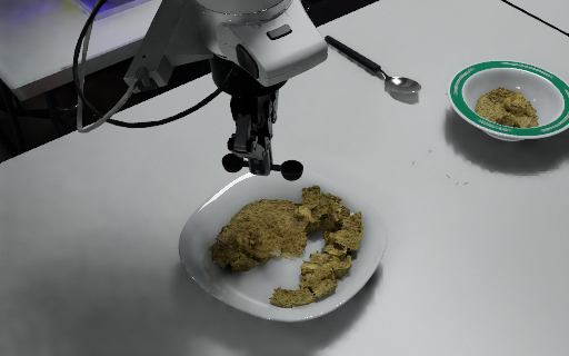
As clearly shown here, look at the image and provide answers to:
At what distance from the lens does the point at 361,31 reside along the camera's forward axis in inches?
49.20

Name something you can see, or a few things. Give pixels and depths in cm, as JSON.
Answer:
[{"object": "green-rimmed white bowl", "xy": [553, 97], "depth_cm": 106.5}]

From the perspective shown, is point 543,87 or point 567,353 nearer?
point 567,353

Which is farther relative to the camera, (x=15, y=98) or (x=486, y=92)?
(x=15, y=98)

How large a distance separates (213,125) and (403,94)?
27.0cm

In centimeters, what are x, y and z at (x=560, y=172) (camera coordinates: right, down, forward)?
(34.5, -0.6, 101.3)

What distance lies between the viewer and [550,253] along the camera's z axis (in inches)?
35.99

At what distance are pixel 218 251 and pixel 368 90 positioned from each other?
0.376 m

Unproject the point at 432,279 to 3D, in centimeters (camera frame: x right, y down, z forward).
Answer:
(16.2, 11.1, 88.4)

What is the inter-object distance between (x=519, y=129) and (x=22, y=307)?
61.5 centimetres

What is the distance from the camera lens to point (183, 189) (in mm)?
987

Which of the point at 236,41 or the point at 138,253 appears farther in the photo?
the point at 138,253

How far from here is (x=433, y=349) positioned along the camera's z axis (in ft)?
2.680

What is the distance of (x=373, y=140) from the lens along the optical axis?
1.057 m

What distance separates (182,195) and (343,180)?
0.649ft

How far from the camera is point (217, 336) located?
32.58 inches

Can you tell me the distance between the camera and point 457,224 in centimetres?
94.7

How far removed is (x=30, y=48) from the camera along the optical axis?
1.172 metres
